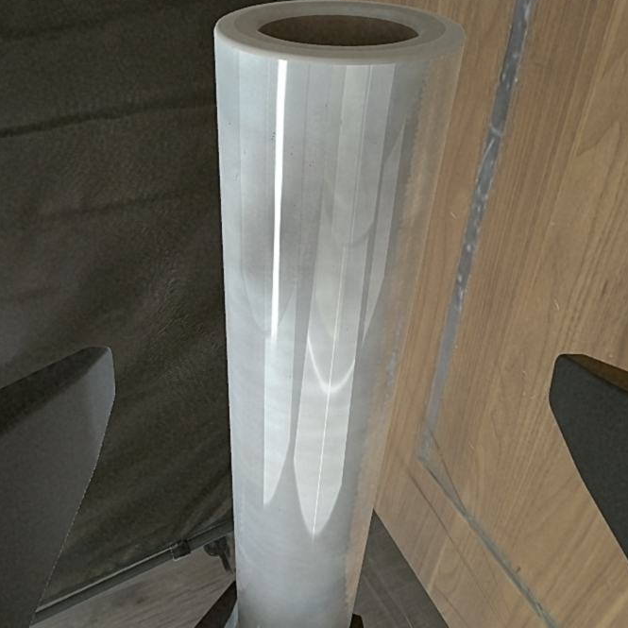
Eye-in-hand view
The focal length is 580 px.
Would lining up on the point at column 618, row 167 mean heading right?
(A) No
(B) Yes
(B) Yes

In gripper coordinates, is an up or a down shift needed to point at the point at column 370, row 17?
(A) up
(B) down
(A) up

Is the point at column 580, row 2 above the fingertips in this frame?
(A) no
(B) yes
(B) yes

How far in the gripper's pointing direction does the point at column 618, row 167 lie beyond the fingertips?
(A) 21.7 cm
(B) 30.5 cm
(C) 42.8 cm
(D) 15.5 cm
(B) 30.5 cm

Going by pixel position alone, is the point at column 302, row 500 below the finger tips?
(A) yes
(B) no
(A) yes

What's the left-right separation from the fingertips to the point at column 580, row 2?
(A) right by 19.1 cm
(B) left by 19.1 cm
(A) right by 19.1 cm

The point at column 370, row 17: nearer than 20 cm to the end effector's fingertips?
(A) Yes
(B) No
(A) Yes

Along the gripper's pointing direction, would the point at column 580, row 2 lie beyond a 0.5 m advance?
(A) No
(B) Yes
(A) No

